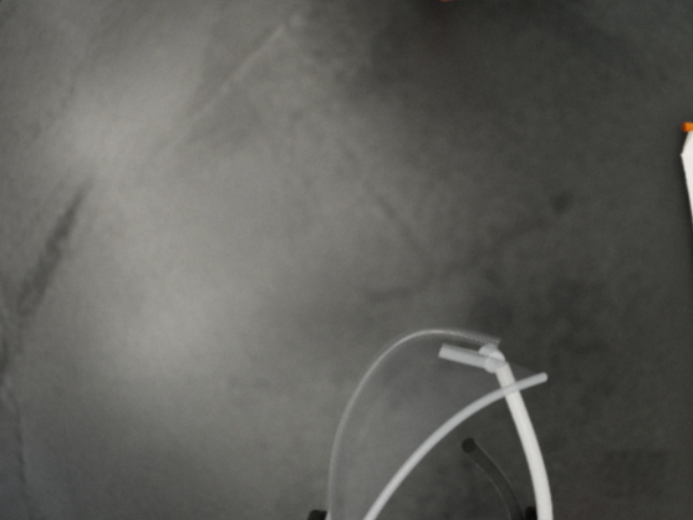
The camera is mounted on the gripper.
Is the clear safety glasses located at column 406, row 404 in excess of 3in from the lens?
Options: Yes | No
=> Yes
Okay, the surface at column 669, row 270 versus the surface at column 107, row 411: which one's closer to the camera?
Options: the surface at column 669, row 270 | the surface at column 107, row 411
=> the surface at column 669, row 270
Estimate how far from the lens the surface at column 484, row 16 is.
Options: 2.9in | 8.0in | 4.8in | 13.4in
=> 8.0in
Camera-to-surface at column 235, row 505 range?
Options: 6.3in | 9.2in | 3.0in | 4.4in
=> 9.2in
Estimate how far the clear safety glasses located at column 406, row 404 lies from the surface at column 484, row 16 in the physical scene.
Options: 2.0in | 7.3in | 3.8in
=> 7.3in
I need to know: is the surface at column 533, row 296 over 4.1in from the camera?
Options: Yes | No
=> Yes
